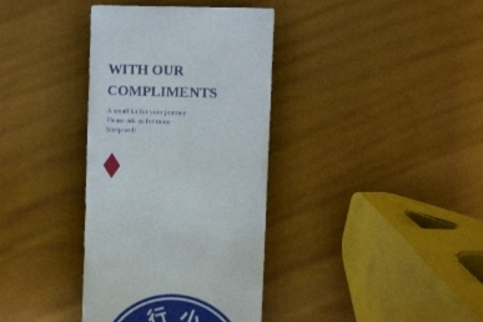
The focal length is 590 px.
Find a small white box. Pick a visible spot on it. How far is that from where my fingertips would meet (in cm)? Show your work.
Where the fingertips would meet: at (144, 217), depth ≈ 9.7 cm
Small white box: at (210, 250), depth ≈ 9.4 cm
Forward = object depth - fingertip depth = 9.4 - 9.7 = -0.3 cm
Right of the fingertips ≈ 1.1 cm
Down from the fingertips ≈ 0.5 cm
Distance = sqrt(forward^2 + right^2 + down^2) = sqrt((-0.3)^2 + 1.1^2 + 0.5^2) = 1.2 cm
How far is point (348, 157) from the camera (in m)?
0.108
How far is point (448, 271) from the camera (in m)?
0.067
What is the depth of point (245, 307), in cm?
9.4
